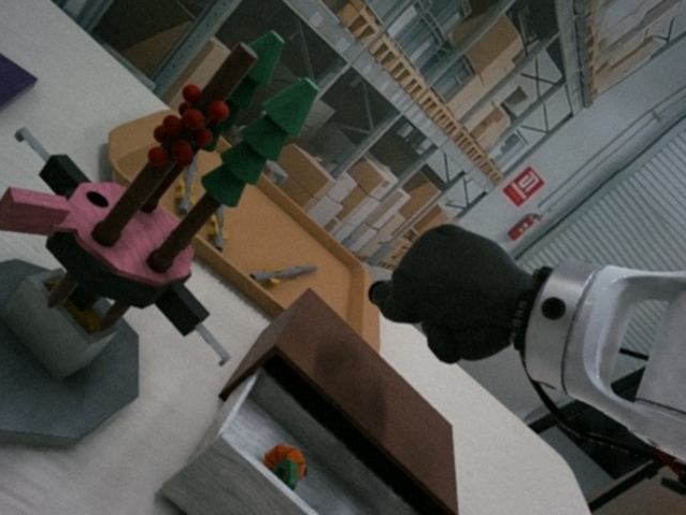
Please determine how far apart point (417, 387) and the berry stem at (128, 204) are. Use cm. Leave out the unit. 58.2
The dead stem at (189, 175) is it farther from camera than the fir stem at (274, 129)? yes
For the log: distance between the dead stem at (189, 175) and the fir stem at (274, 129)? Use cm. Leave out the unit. 41.9
